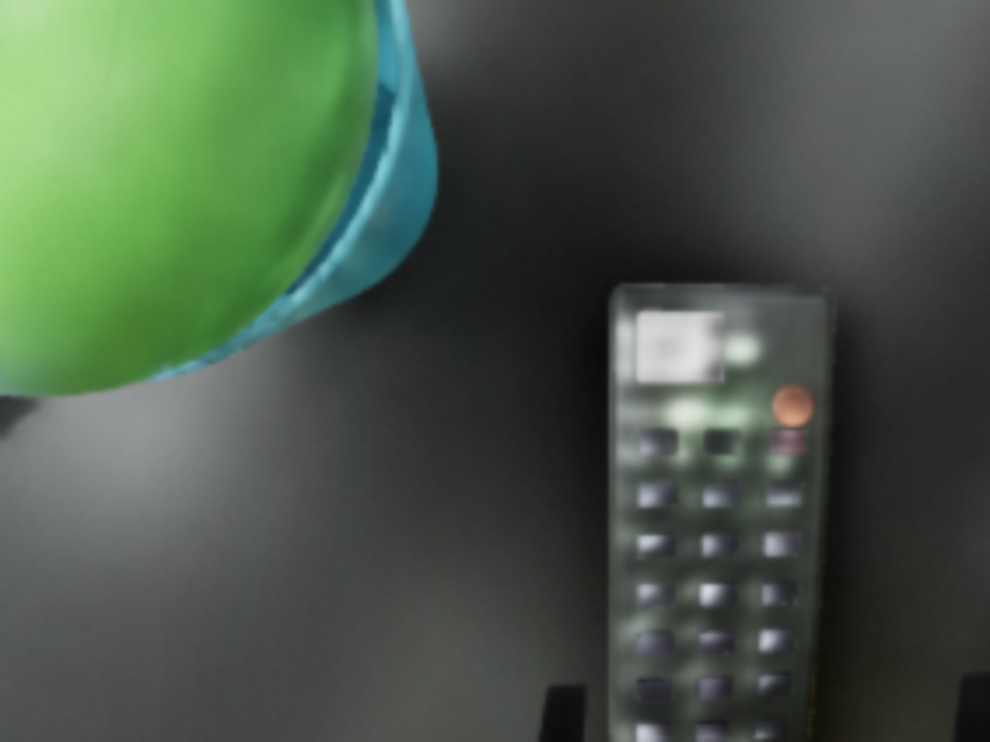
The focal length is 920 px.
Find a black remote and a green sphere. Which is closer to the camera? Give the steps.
Black remote: at (704, 516), depth ≈ 18.2 cm
Green sphere: at (120, 43), depth ≈ 6.3 cm
Depths: 6.3 < 18.2
Closer: green sphere
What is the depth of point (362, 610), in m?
0.206
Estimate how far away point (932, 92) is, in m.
0.189
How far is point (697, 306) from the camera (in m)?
0.172
